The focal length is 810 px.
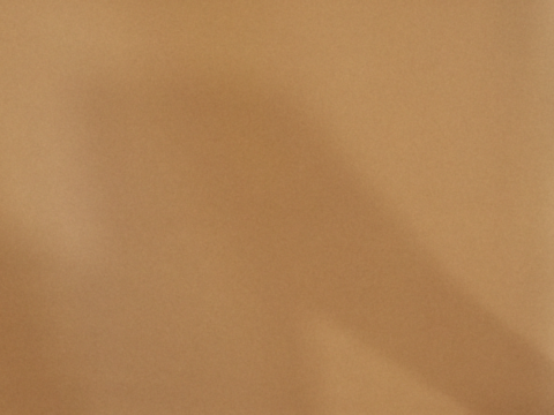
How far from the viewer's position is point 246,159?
90 millimetres

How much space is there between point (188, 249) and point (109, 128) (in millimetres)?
16

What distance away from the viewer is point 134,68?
86 mm

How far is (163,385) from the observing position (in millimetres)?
98

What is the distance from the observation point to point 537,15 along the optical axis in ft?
0.284

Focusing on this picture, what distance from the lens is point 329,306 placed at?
96mm

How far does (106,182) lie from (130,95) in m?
0.010

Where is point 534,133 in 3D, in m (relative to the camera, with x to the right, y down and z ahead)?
(0.029, -0.008, 0.091)

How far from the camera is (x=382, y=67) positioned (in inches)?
3.44

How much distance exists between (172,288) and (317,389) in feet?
0.073

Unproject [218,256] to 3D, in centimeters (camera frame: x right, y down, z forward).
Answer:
(-0.7, 0.6, 9.3)

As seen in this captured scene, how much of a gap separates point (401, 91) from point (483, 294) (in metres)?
0.027

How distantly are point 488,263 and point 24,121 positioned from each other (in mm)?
55

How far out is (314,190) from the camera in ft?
0.300

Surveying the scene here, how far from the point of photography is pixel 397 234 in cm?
9.4

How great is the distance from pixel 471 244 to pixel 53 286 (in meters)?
0.049

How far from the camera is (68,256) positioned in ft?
0.303

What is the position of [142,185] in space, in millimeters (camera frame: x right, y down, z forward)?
(-15, -3, 90)
